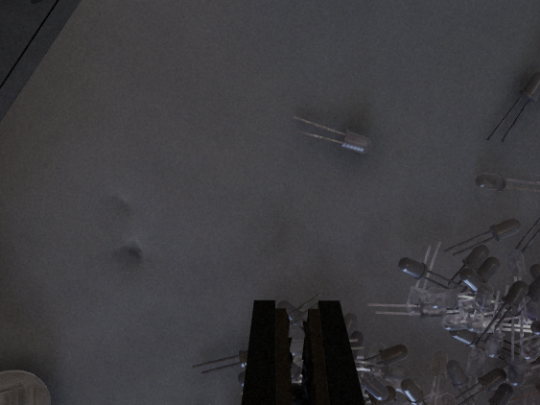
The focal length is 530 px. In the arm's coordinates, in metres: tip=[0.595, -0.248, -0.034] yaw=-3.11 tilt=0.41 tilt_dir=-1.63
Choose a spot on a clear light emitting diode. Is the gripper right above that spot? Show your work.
Clear light emitting diode: pixel (513, 375)
Going straight down, the gripper lands at: (277, 264)
Error right in the picture ≈ 0.075 m
Error up in the picture ≈ -0.032 m
Picture right, in the arm's axes = (cos(yaw), sin(yaw)) = (cos(-3.11), sin(-3.11)) = (-1.000, -0.032)
Picture up, in the arm's axes = (-sin(yaw), cos(yaw)) = (0.032, -1.000)
Move = error right × picture right + error up × picture up = 0.075 × (-1.000, -0.032) + (-0.032) × (0.032, -1.000) = (-0.076, 0.030) m
Goal = tip + move = (0.595, -0.248) + (-0.076, 0.030) = (0.519, -0.218) m
Distance to move = √((-0.076)² + 0.030²) = 0.082 m
Lined up (within 0.02 m)? 0.082 ≥ 0.02, so no
